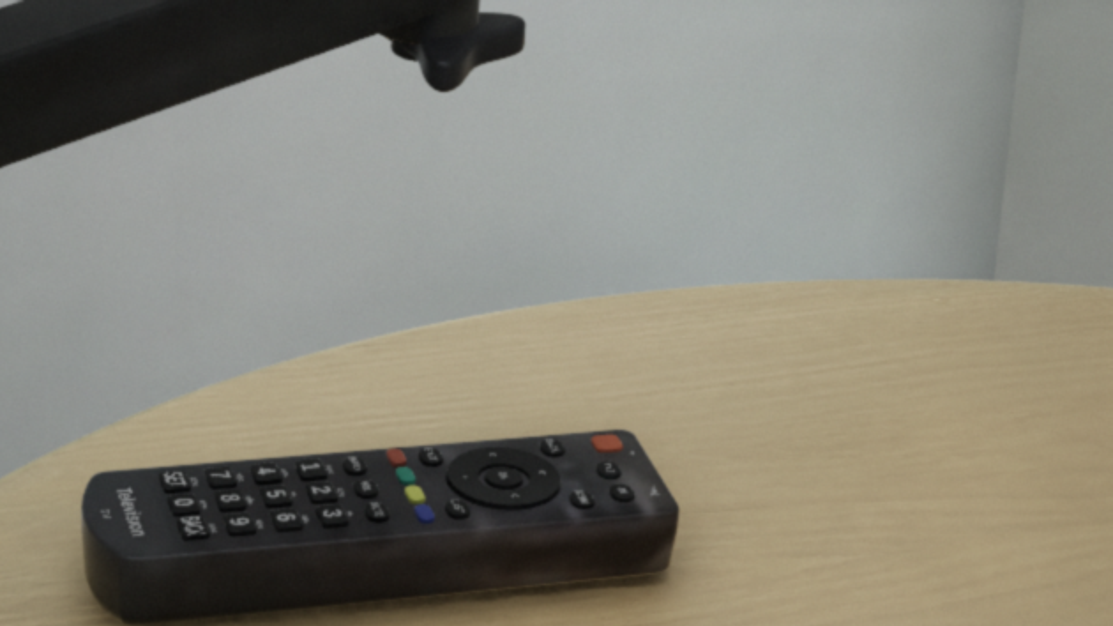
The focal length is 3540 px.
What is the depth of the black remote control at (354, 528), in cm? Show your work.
Physical size ≈ 16.1 cm
Edge pixels: (83, 551), (676, 502)
Size in pixels = sqrt((676 - 83)^2 + (551 - 502)^2) = 595 px
Distance = focal length * physical size / size in pixels = 3540 * 16.1 / 595 = 95.8 cm
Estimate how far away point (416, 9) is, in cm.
69.8
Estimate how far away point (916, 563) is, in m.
0.98
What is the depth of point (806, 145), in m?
1.50
